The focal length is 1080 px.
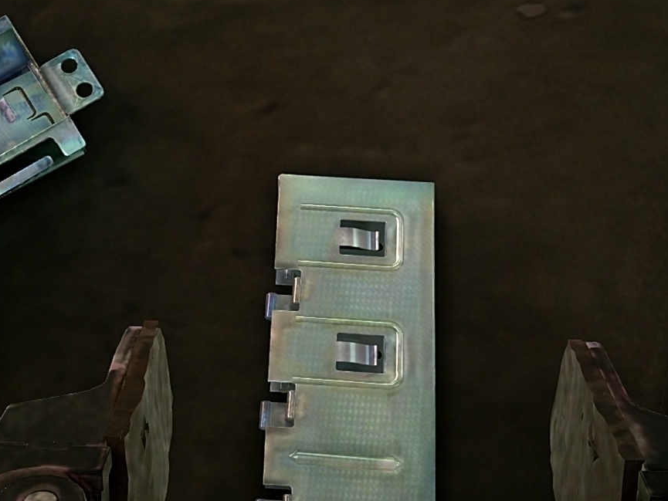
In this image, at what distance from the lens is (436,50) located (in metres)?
0.243

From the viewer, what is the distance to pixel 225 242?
22.7cm

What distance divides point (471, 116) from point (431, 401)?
0.069 m

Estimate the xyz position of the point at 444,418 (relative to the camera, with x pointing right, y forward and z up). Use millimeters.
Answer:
(22, 217, -33)

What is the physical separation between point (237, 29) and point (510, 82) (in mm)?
63

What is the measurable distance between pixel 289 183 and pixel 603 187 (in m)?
0.070

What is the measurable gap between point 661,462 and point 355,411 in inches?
3.19

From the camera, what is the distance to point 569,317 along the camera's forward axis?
0.736 ft

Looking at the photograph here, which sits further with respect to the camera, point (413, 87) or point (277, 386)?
point (413, 87)

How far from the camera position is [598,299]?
226 mm

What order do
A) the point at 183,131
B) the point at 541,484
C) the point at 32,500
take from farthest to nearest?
1. the point at 183,131
2. the point at 541,484
3. the point at 32,500

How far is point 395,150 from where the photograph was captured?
23.5 centimetres

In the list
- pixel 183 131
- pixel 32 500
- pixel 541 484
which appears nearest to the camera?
pixel 32 500

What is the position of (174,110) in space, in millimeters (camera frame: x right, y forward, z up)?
(-35, 236, 31)

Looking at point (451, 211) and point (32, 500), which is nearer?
point (32, 500)

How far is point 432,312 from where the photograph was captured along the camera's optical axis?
0.682 ft

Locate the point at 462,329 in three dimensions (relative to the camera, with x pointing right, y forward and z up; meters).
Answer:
(0.026, 0.223, -0.016)

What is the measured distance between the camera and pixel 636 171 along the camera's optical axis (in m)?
0.235

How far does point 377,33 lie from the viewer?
24.4 centimetres

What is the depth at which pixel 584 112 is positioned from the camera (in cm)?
23.9

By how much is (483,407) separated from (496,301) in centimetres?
2.2

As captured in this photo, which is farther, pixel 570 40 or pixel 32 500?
pixel 570 40

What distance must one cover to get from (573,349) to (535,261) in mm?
72
